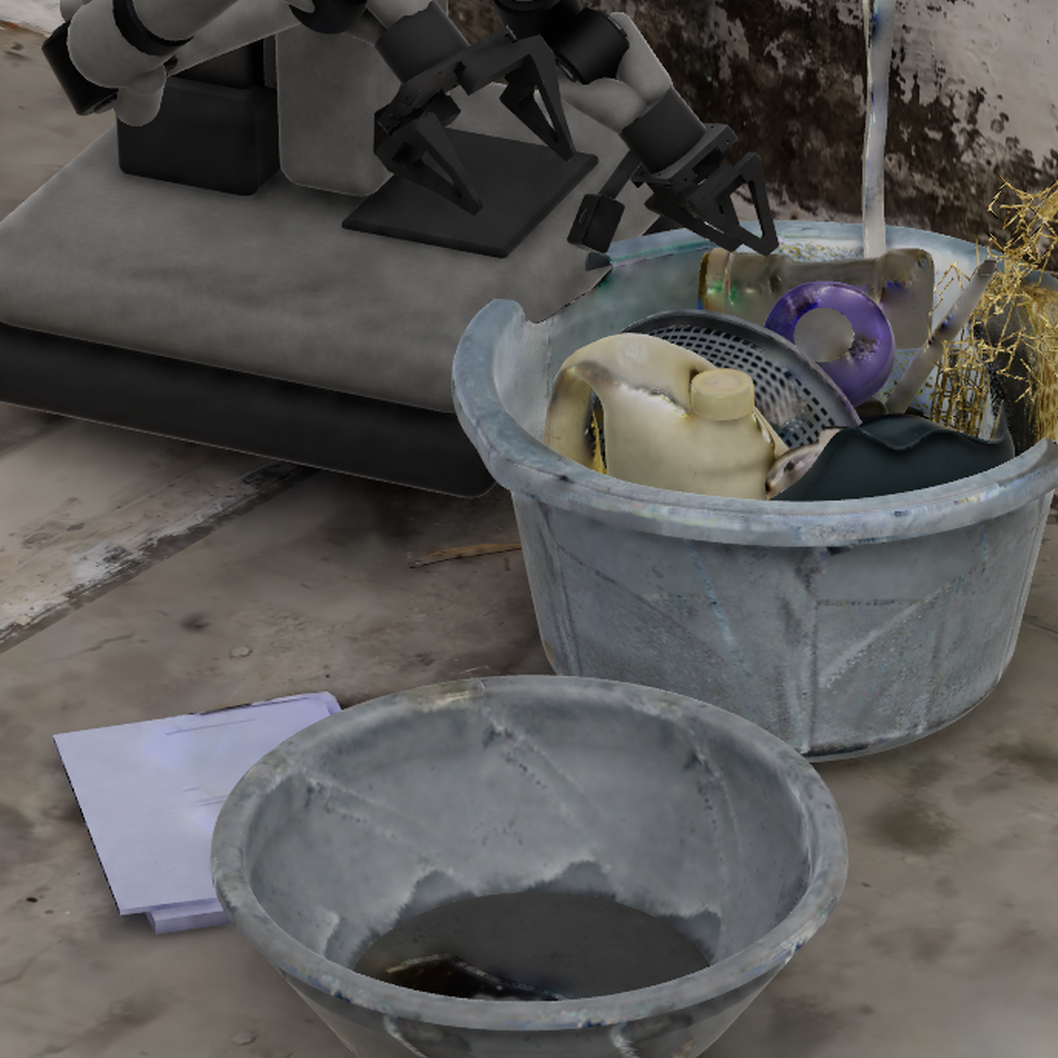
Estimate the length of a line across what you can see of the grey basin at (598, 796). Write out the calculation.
Real size ≈ 44.5 cm
Edges: (211, 866), (848, 866)
Apparent size = 848 - 211 = 637 px
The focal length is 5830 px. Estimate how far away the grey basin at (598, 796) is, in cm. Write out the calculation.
Depth = focal length * real size / apparent size = 5830 * 44.5 / 637 = 407.3 cm
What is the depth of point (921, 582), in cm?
436.8
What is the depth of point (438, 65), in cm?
418.0
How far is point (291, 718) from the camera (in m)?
4.483
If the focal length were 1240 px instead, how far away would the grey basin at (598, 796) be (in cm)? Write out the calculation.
Depth = focal length * real size / apparent size = 1240 * 44.5 / 637 = 86.6 cm
